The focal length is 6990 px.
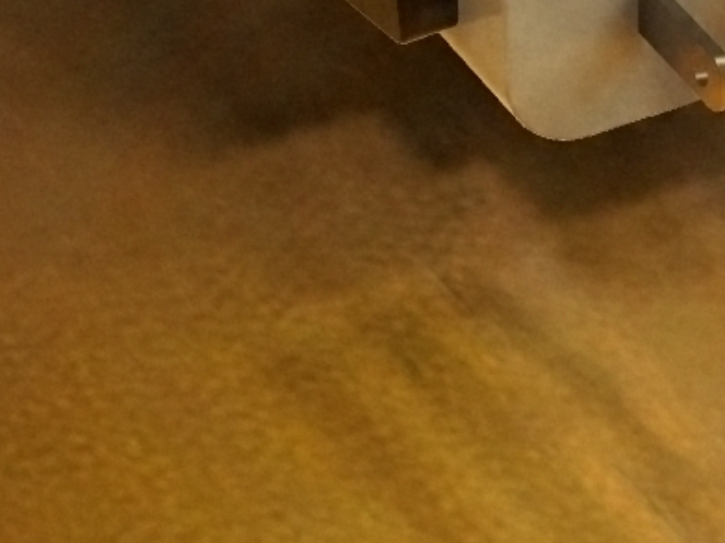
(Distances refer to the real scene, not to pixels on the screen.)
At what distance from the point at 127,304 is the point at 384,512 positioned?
40 millimetres

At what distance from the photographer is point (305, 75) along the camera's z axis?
69.1 centimetres

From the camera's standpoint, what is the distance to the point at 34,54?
695mm

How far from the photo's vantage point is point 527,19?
2.136 feet

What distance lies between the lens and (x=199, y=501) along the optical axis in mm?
640

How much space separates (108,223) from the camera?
0.673 meters

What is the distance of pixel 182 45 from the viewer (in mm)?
695

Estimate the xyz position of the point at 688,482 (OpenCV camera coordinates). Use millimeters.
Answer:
(30, 19, 640)

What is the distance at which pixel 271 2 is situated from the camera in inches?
27.58

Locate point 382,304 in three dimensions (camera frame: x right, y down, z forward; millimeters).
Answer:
(2, 3, 662)

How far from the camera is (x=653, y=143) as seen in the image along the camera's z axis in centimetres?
68.0

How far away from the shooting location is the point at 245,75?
0.691m

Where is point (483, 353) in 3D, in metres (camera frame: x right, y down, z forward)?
(0.011, 0.008, 0.656)
